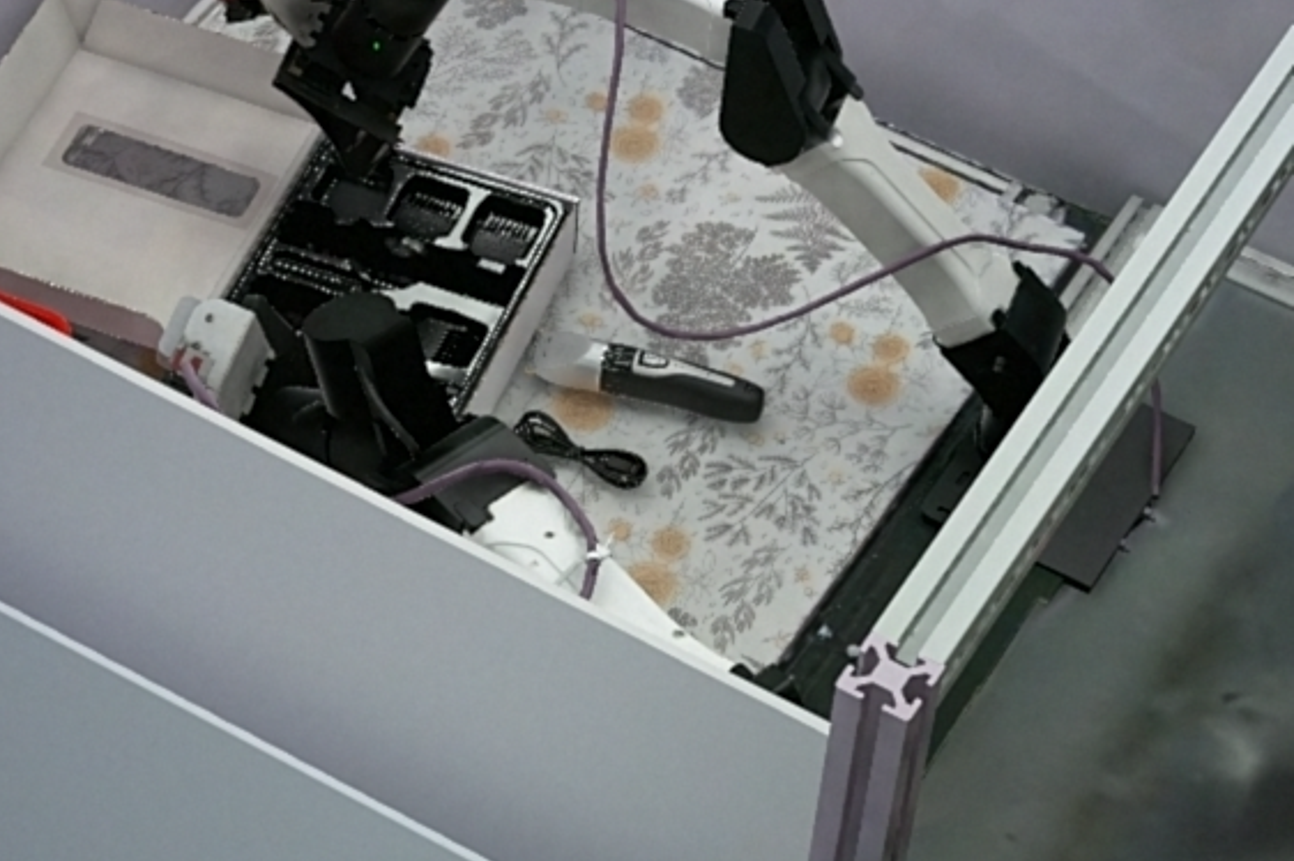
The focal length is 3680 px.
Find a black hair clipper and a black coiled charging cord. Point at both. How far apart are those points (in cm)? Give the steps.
Black hair clipper: pixel (599, 355), depth: about 273.1 cm
Black coiled charging cord: pixel (629, 466), depth: about 269.7 cm
Offset across the image: about 8.4 cm
Depth offset = 273.1 - 269.7 = 3.4 cm
Total distance = sqrt(offset across the image^2 + depth offset^2) = sqrt(8.4^2 + 3.4^2) = 9.1 cm
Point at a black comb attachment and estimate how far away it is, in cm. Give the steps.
Pixel: (496, 252)
Edges: (472, 231), (531, 249)
Span in the image = sqrt((531 - 472)^2 + (249 - 231)^2) = 62 px
Physical span: about 4.8 cm
Distance from the camera = focal length * physical span / span in the image = 3680 * 4.8 / 62 = 284.9 cm
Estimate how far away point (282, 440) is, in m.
2.204
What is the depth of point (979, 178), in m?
2.943
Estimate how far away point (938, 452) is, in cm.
274.7
